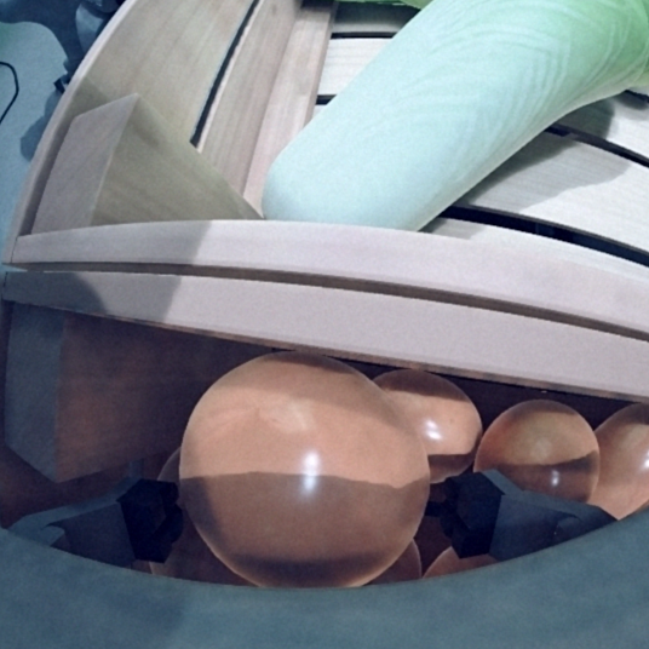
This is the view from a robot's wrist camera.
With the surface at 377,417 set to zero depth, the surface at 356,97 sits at 37mm.
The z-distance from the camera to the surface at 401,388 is 119mm.
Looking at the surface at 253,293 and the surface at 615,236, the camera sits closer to the surface at 253,293.
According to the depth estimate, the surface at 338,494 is 50mm from the camera.
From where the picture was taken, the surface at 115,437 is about 68mm away.
